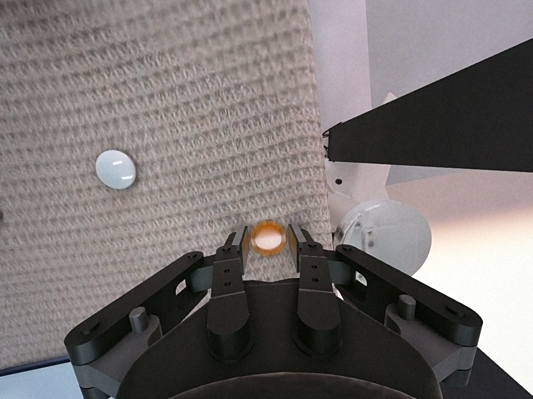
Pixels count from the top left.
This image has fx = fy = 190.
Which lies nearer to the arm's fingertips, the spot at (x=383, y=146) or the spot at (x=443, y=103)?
the spot at (x=443, y=103)
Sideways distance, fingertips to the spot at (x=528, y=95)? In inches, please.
11.1 inches right
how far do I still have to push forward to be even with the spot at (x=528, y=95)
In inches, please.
around 3.1 inches
